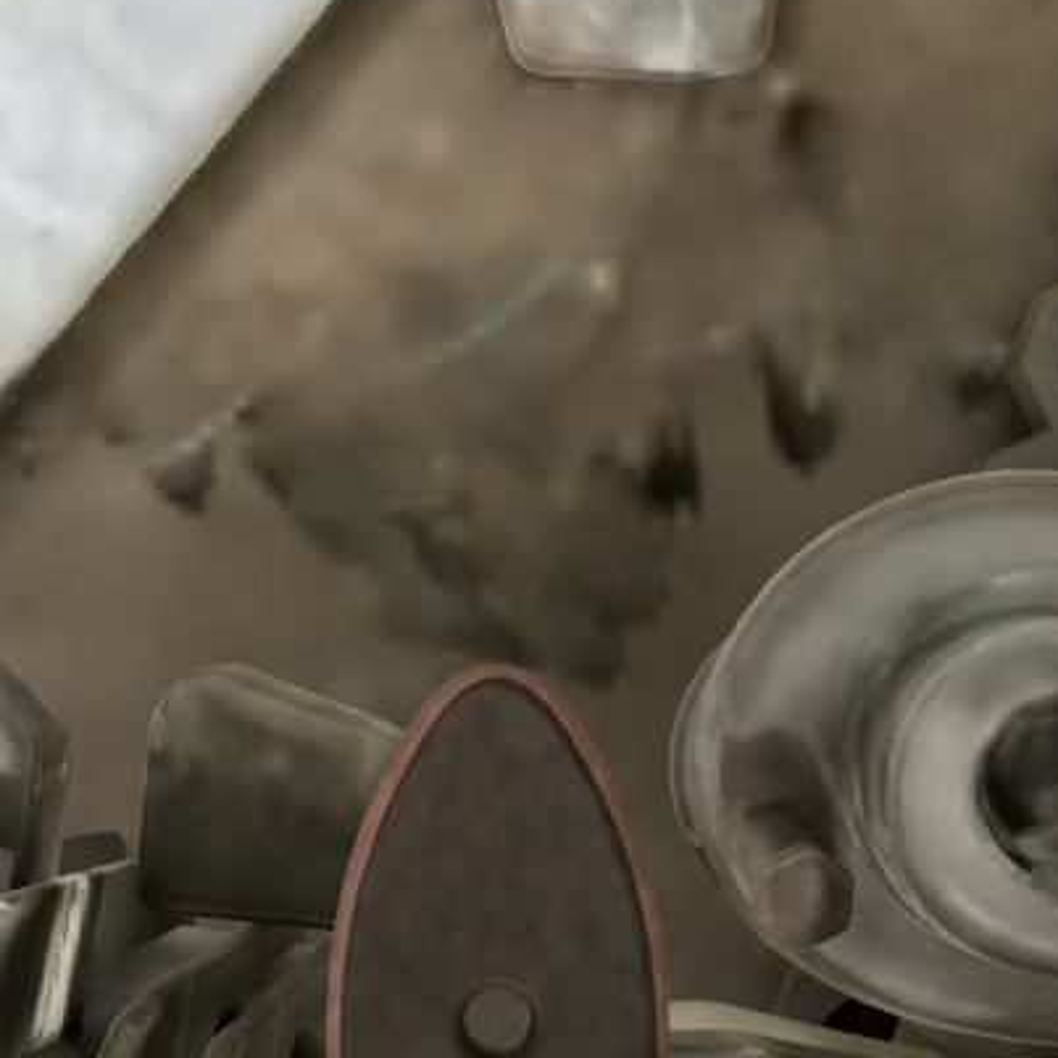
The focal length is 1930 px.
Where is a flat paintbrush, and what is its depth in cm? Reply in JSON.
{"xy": [561, 917], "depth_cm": 16.8}
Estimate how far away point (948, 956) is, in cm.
18.6
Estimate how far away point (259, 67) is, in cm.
43.0
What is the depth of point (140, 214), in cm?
42.8
